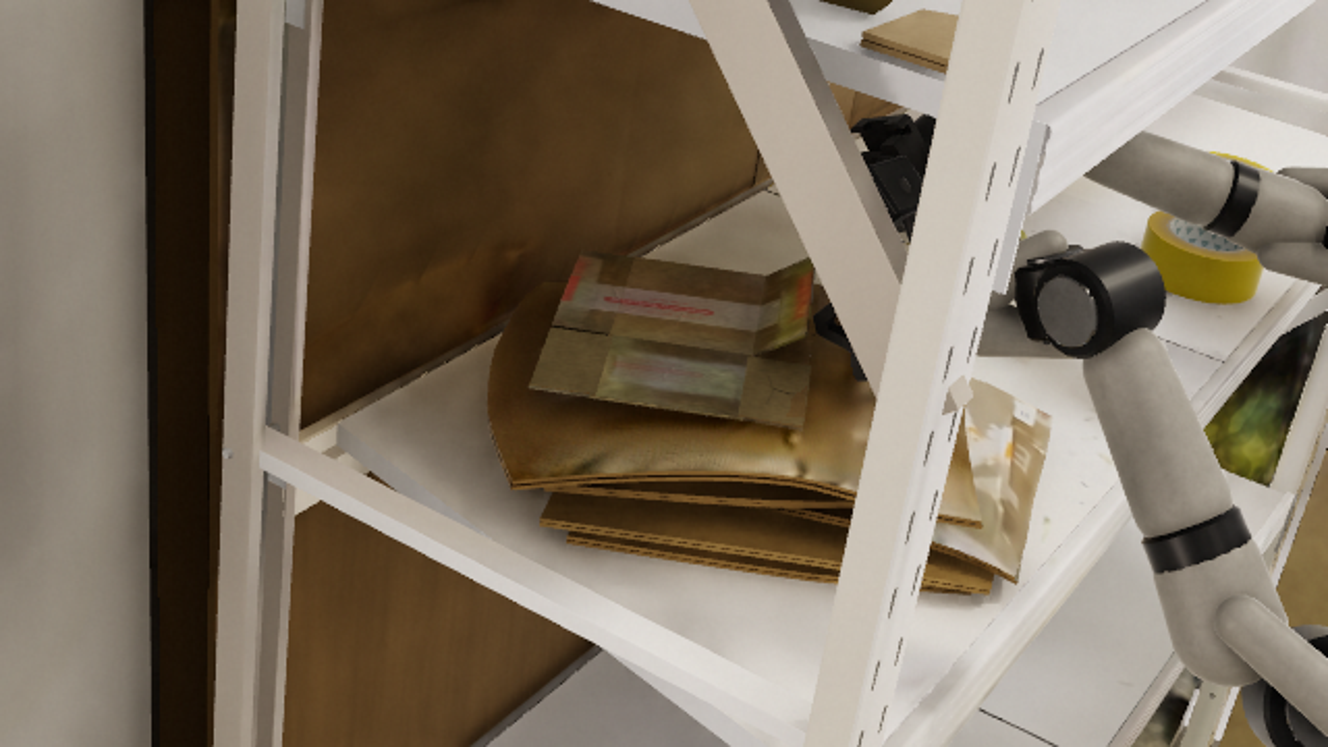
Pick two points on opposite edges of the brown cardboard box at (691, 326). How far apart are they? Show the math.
Real span: about 19.0 cm
Edge pixels: (558, 305), (811, 345)
Apparent span = sqrt((811 - 558)^2 + (345 - 305)^2) = 256 px
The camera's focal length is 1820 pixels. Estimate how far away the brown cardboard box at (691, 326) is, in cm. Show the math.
Distance = focal length * real span / apparent span = 1820 * 19.0 / 256 = 135.1 cm
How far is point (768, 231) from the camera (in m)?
1.77
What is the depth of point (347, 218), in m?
1.32
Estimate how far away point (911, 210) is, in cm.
123.5
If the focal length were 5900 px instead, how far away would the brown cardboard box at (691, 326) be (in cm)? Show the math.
Distance = focal length * real span / apparent span = 5900 * 19.0 / 256 = 437.9 cm
